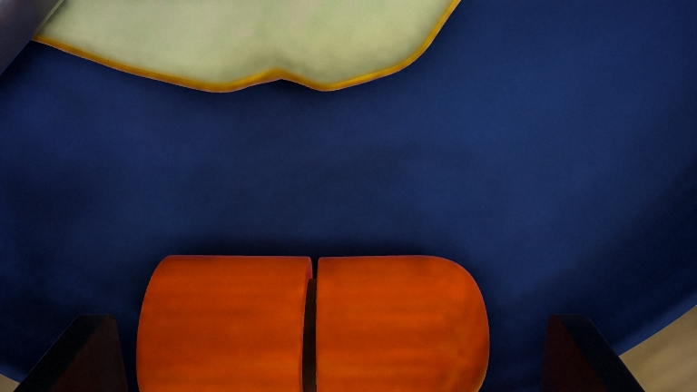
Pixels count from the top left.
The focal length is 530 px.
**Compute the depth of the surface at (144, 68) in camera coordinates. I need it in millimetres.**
approx. 95 millimetres

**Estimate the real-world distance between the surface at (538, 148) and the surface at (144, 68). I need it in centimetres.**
approx. 8.5 centimetres

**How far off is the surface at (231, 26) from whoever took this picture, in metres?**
approx. 0.093 metres

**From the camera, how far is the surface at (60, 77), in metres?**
approx. 0.114 metres

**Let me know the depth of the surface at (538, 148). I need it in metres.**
approx. 0.120 metres

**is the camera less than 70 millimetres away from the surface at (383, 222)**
no

